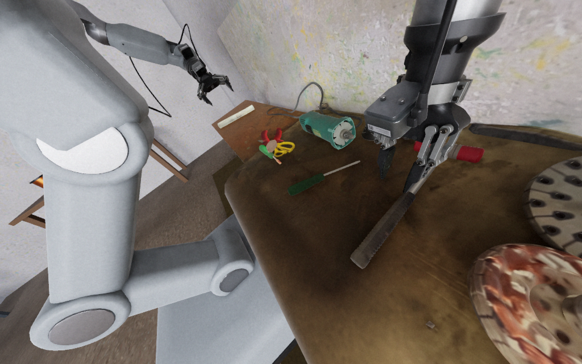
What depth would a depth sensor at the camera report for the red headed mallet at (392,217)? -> ~27.7 cm
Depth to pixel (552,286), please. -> ~16.3 cm
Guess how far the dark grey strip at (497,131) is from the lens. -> ~30.6 cm
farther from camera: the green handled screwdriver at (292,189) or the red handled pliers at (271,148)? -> The red handled pliers
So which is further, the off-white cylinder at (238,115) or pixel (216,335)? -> The off-white cylinder at (238,115)
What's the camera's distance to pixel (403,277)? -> ~24.2 cm
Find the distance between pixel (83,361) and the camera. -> ~101.5 cm
